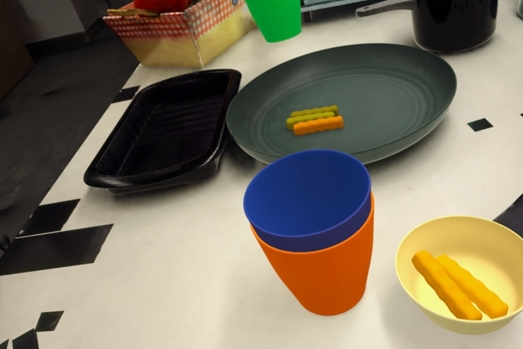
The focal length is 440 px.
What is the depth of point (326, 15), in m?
0.813
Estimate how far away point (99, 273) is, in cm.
38.1
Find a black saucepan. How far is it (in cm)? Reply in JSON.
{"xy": [451, 9], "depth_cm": 54.2}
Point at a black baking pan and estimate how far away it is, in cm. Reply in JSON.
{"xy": [182, 115], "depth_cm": 58.9}
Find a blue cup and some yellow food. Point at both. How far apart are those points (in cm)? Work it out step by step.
Blue cup: at (283, 214), depth ≈ 30.8 cm
Yellow food: at (462, 311), depth ≈ 26.1 cm
Offset in the image plane ≈ 12.0 cm
Depth offset = 30.8 − 26.1 = 4.7 cm
Distance = √(offset in the image plane² + depth offset²) = √(12.0² + 4.7²) = 12.9 cm
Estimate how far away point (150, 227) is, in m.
0.418
